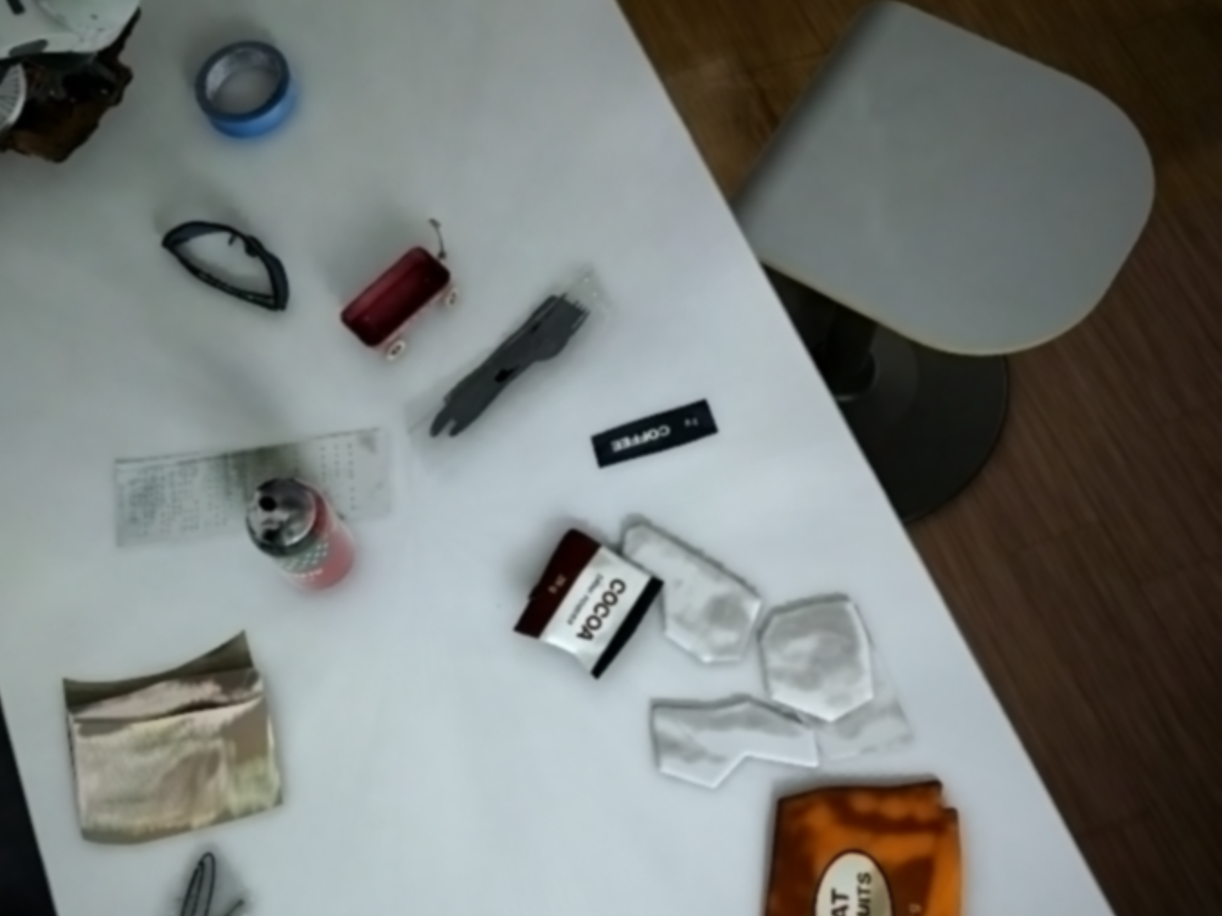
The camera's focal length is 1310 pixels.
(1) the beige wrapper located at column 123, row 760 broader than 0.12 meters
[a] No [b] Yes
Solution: [b] Yes
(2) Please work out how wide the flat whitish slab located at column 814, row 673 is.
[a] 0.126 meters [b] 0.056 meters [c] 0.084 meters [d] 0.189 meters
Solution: [c] 0.084 meters
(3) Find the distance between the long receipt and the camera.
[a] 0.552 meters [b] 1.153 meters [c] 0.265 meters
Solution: [b] 1.153 meters
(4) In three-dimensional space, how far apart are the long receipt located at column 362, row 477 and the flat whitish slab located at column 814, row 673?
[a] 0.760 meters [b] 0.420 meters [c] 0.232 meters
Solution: [b] 0.420 meters
